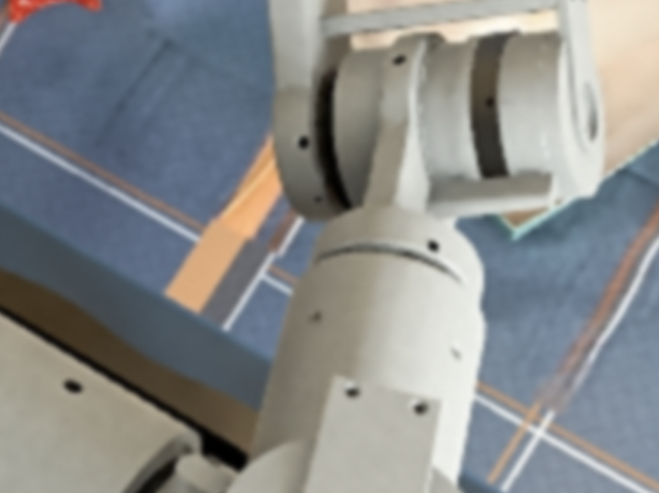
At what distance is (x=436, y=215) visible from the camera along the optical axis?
118.2cm

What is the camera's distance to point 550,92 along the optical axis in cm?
116.2

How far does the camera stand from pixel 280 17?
47.88 inches

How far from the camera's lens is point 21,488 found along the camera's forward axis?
0.920 meters

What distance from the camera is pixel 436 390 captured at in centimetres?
107.7

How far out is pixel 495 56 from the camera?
46.43 inches

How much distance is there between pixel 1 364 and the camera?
947mm

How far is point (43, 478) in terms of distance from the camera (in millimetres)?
920
